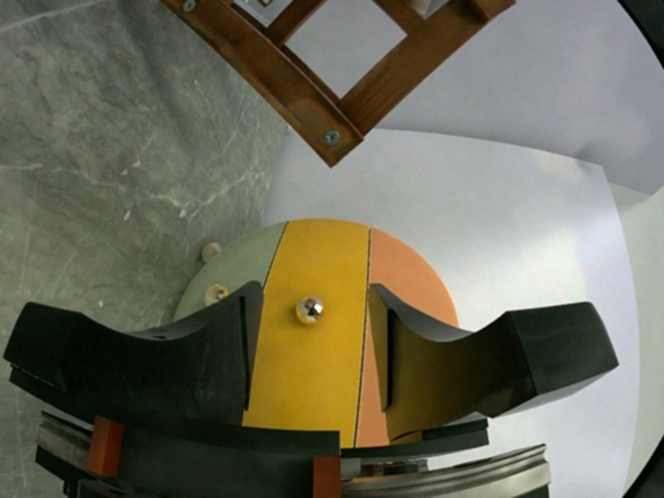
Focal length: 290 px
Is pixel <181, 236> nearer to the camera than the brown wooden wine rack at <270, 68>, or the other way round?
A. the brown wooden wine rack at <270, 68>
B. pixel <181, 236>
A.
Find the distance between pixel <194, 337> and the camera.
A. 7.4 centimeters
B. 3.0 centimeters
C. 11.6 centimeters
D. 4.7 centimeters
A.
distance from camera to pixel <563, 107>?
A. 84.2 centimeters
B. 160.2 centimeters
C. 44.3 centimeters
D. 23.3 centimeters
C.
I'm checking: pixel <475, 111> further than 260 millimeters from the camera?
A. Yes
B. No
A.
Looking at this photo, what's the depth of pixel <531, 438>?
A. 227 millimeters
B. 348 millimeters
B.
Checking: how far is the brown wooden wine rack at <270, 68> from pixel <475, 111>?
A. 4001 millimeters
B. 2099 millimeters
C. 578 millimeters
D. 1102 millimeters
C.
